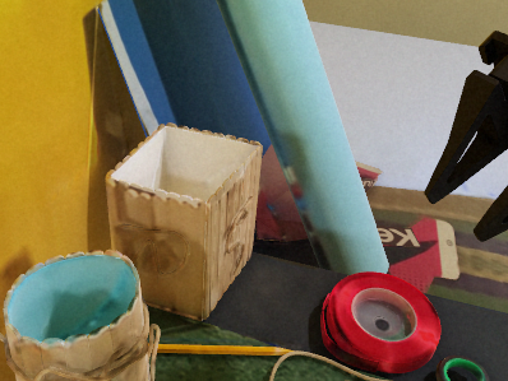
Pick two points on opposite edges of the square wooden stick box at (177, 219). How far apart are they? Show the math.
True size ≈ 15.8 cm
Endpoints: (169, 310), (187, 126)
Apparent size = √((187 - 169)² + (310 - 126)²) = 185 px
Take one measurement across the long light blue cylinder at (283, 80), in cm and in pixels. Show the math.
True size ≈ 9.7 cm
Endpoints: (252, 93), (322, 66)
Apparent size = √((322 - 252)² + (93 - 66)²) = 75 px
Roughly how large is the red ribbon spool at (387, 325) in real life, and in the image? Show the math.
True size ≈ 9.8 cm
Endpoints: (323, 304), (438, 342)
Apparent size = √((438 - 323)² + (342 - 304)²) = 121 px
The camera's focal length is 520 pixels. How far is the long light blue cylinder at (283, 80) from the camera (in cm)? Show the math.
Depth = focal length × true size / apparent size = 520 × 9.7 / 75 = 67.3 cm
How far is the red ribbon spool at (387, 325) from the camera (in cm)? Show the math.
Depth = focal length × true size / apparent size = 520 × 9.8 / 121 = 42.1 cm
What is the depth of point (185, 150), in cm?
46.2
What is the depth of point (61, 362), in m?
0.265
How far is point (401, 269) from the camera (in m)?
0.800
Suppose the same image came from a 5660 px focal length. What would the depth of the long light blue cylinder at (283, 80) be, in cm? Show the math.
Depth = focal length × true size / apparent size = 5660 × 9.7 / 75 = 732.0 cm
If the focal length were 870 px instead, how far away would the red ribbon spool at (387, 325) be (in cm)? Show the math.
Depth = focal length × true size / apparent size = 870 × 9.8 / 121 = 70.5 cm
